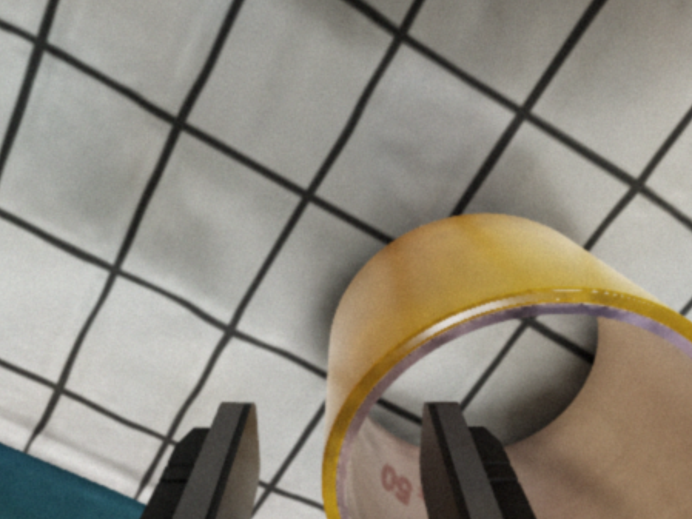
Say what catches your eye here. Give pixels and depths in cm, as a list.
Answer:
- yellow tape roll (677,395): 11.4 cm

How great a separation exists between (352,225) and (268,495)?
0.101m

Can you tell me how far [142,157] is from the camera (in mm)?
136

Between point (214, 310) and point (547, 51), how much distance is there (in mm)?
115

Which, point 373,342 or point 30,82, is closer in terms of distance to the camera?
point 373,342

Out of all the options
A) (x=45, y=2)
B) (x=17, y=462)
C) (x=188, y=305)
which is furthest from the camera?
(x=17, y=462)

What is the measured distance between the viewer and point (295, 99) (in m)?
0.131

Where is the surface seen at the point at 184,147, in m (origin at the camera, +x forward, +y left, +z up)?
(0.135, 0.044, 0.030)

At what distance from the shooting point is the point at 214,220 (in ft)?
0.464

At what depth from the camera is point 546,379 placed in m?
0.158

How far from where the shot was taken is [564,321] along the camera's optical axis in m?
0.152

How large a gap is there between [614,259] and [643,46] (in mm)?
57

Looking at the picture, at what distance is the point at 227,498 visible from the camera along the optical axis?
83mm

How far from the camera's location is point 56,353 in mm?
155

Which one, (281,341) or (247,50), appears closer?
(247,50)

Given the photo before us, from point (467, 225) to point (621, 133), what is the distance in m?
0.049

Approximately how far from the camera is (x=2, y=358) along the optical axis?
0.156 meters

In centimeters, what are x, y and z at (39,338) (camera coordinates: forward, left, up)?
(15.3, 9.5, -2.4)
